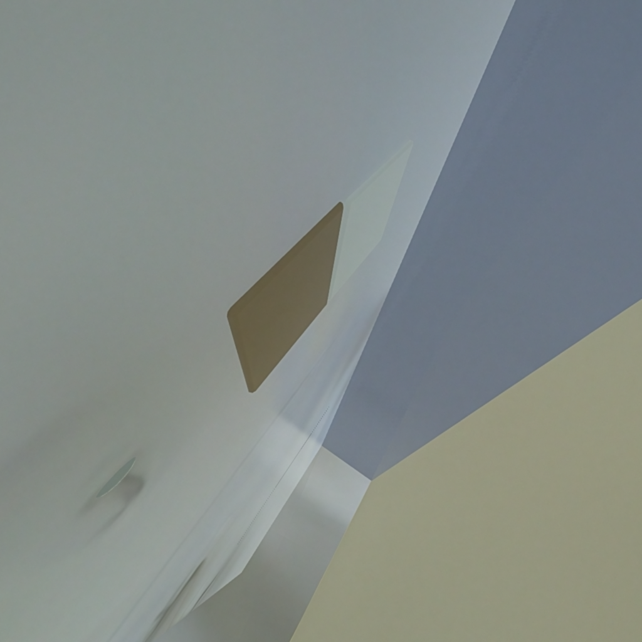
farther target (the point at (294, 270), the point at (269, 369)) = point at (269, 369)
distance the brown square panel near (261, 308) to the point at (268, 291) (centimeters) = 1
the brown square panel near (261, 308) depth (from camera) (centimeters) = 14
camera depth of the point at (289, 279) (centimeters) = 15
distance from camera to the point at (287, 299) (centimeters) = 16
the point at (268, 291) distance from viewpoint (centimeters) = 14
front-most of the point at (296, 321), the point at (290, 296) = point at (290, 296)
the point at (296, 321) to the point at (290, 296) dist (centimeters) = 3
